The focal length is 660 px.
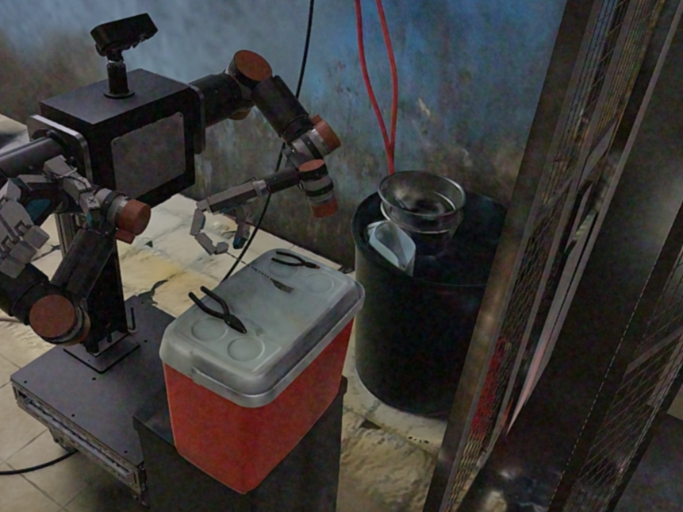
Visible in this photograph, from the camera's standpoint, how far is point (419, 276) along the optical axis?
231.9 centimetres

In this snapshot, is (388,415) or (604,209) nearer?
(604,209)

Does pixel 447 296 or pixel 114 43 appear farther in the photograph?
pixel 447 296

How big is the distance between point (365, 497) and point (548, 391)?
0.947 m

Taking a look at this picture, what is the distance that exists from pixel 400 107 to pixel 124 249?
155.7cm

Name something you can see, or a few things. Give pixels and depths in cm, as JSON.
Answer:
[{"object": "black pliers", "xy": [231, 321], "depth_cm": 142.4}, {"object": "black cable", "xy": [15, 472], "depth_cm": 221.4}, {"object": "silver metal bowl", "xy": [433, 195], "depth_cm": 250.5}]

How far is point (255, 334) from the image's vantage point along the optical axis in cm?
141.5

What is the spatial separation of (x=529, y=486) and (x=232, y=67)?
1742mm

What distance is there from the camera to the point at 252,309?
1480 millimetres

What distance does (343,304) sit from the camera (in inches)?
60.33

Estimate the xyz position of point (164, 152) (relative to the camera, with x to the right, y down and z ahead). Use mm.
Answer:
(-442, -260, 1633)

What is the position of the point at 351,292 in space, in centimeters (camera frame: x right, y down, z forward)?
(2.4, 8.7, 156.6)

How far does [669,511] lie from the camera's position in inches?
91.50

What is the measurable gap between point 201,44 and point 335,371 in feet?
6.779

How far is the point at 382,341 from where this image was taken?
2404 millimetres

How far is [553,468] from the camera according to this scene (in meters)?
2.428

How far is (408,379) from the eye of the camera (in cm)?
245.0
